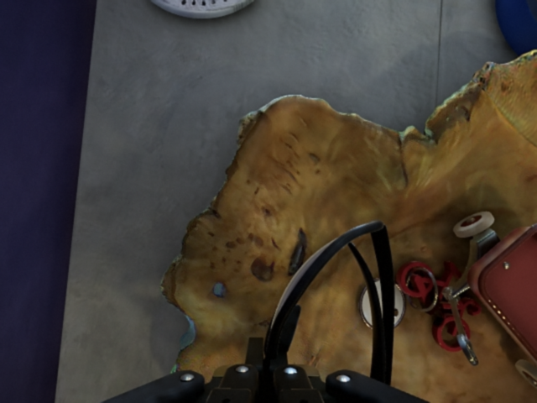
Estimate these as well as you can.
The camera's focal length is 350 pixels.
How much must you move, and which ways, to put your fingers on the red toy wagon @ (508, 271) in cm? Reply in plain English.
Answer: The three-part move needed to put the fingertips on the red toy wagon @ (508, 271) is 12.5 centimeters right, 4.0 centimeters up and 1.0 centimeters forward.
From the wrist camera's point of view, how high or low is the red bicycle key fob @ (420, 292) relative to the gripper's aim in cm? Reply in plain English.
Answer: Measured in the wrist cam image, the red bicycle key fob @ (420, 292)'s vertical distance from the end effector's aim line is 2.5 centimeters up.
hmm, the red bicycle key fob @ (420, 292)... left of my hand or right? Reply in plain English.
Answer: Horizontally, the red bicycle key fob @ (420, 292) is offset from the gripper to the right.
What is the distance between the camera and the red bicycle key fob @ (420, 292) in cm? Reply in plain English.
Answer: The z-distance from the camera to the red bicycle key fob @ (420, 292) is 20.2 centimeters.
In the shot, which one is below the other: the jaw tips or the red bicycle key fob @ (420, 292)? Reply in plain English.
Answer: In the shot, the jaw tips are below the red bicycle key fob @ (420, 292).
